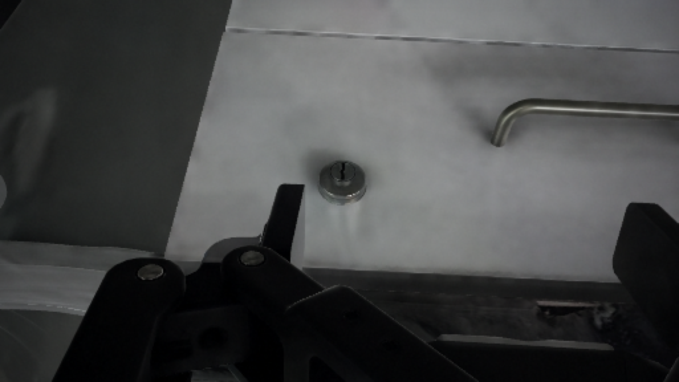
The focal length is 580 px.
Between the surface at 613,166 and the surface at 125,218, the object deeper in the scene is the surface at 125,218.
The surface at 170,374 appears at a camera distance of 11 cm.
The surface at 170,374 lies at a distance from the surface at 613,166 of about 25 cm.
The z-distance from the camera to the surface at 541,218 is 27 cm.
For the surface at 195,100 versus the surface at 308,155, closer to the camera is the surface at 308,155.
The distance between the camera and the surface at 235,163 comes out to 28 cm.
The straight-line distance between the surface at 195,100 and the surface at 308,155 is 26 cm.
